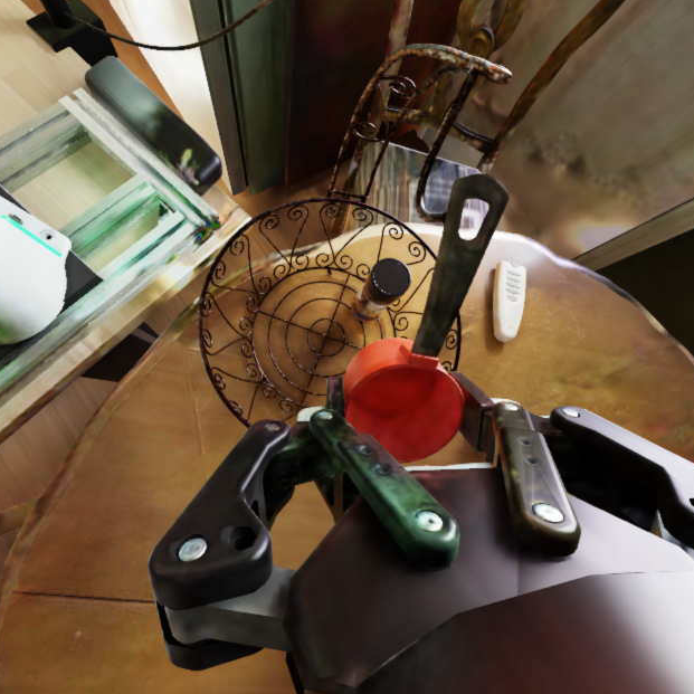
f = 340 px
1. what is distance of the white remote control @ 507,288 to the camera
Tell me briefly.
The white remote control @ 507,288 sits about 54.0 cm away.
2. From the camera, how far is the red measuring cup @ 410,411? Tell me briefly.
18.5 cm.
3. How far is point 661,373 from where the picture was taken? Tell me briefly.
I'd say 60.2 cm.
